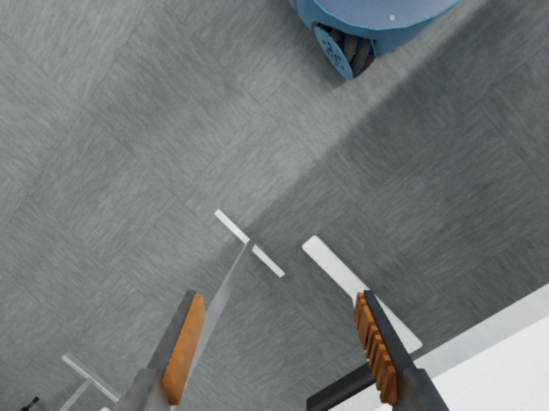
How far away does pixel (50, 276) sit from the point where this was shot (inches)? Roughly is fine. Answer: approx. 51 inches
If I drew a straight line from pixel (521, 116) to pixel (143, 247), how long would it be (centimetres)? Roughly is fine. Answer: approx. 149 centimetres
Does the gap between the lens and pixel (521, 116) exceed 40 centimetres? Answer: yes
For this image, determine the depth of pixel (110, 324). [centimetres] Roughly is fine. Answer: approx. 133 centimetres
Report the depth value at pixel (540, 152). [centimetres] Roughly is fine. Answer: approx. 88 centimetres
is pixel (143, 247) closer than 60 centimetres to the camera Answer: no
